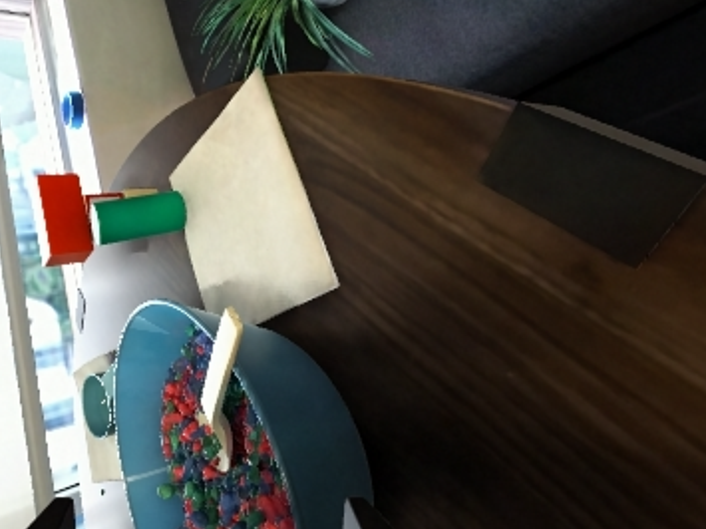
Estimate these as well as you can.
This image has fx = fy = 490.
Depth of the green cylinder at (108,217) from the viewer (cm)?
27.7
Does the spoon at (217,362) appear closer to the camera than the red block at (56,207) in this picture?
yes
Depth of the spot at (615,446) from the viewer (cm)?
17.4
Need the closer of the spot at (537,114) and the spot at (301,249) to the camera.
spot at (537,114)
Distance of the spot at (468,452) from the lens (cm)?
20.5
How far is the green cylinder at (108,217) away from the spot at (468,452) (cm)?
22.6
